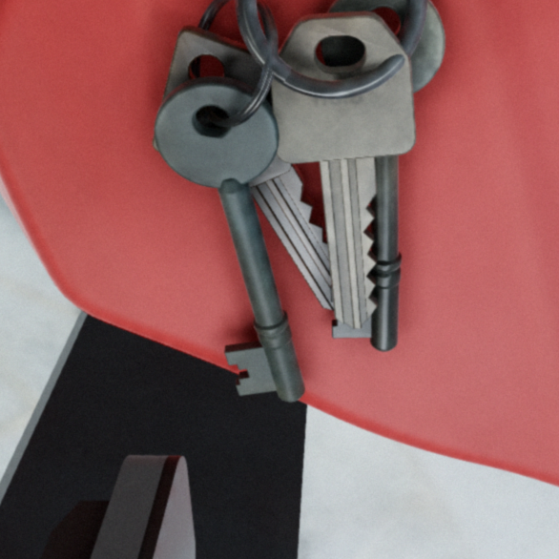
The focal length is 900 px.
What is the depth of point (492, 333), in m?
0.189
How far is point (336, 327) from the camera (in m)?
0.182
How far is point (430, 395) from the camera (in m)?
0.196
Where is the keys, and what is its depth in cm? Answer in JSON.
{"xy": [325, 114], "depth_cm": 15.3}
